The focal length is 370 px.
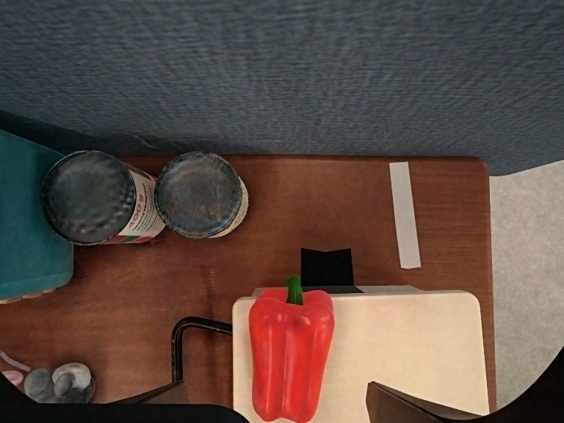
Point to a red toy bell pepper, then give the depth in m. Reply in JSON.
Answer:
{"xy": [283, 371], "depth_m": 0.176}

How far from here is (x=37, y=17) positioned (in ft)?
0.41

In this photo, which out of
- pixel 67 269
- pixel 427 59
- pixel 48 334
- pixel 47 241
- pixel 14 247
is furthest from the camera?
pixel 48 334

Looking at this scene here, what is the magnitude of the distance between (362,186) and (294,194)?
0.06 m

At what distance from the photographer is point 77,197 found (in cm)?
24.8

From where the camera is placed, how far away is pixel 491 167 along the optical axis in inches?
15.15

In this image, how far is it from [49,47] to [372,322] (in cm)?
20.9

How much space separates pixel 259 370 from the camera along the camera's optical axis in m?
0.18

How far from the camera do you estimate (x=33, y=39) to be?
14.0 centimetres

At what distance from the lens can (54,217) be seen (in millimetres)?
247

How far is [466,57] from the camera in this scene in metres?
0.15

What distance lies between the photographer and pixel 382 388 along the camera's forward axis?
5.15 inches

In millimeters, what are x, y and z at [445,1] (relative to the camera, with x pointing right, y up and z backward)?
(52, 67, -116)

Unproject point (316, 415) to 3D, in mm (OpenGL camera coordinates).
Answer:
(20, -119, -214)

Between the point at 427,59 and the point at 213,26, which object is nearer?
the point at 213,26

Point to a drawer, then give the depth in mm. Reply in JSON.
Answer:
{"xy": [213, 327], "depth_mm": 275}

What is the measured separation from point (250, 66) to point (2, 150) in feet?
0.56

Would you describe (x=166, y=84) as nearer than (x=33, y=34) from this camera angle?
No

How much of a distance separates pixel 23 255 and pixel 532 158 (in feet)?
1.40
